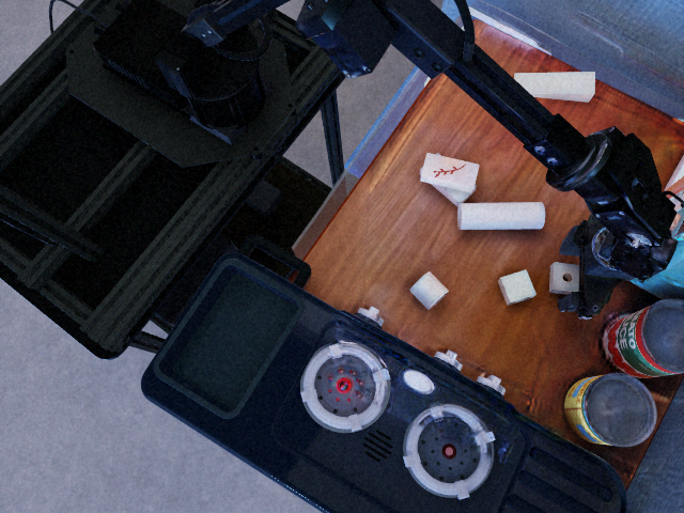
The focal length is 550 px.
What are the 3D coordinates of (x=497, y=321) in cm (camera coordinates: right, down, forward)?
(16.8, 7.0, 59.9)

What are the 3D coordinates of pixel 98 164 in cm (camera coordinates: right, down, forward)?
(-31.3, -11.9, 71.2)

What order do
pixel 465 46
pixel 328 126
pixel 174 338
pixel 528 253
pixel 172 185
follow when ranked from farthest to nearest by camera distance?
pixel 328 126, pixel 172 185, pixel 528 253, pixel 174 338, pixel 465 46

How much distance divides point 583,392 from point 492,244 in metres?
0.183

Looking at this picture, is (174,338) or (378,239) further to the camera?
(378,239)

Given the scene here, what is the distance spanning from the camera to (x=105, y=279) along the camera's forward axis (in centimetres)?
66.8

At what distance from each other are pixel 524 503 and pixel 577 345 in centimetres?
17.6

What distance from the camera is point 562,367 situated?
58.2 centimetres

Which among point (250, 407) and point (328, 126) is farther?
point (328, 126)

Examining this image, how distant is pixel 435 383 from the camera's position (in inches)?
21.43

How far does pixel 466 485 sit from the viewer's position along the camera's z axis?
51.0 centimetres

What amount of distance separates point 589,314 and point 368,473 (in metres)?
0.260

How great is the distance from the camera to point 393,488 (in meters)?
0.520

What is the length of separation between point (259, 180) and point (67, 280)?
0.262 m

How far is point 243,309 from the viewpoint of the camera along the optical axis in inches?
23.80

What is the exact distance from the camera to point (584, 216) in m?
0.626

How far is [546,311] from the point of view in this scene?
0.599 meters
